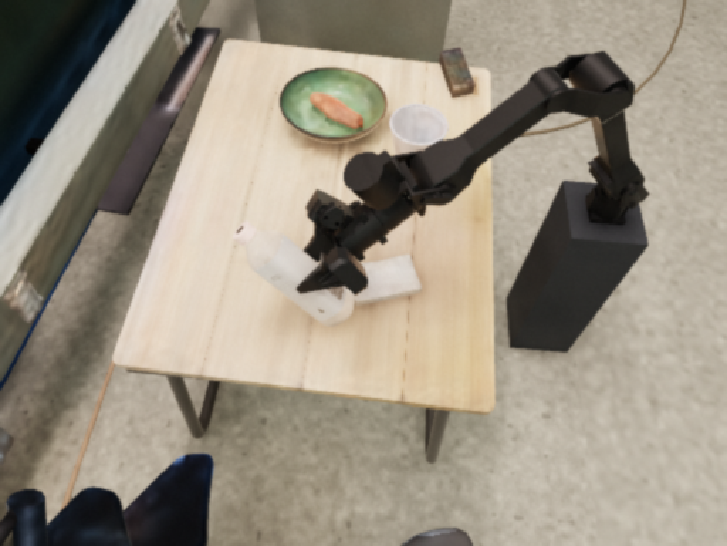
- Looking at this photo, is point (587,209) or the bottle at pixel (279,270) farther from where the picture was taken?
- point (587,209)
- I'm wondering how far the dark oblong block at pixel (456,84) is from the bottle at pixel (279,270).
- 64.8 centimetres
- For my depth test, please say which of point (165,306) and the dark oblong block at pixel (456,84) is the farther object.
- the dark oblong block at pixel (456,84)
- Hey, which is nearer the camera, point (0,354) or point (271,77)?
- point (0,354)
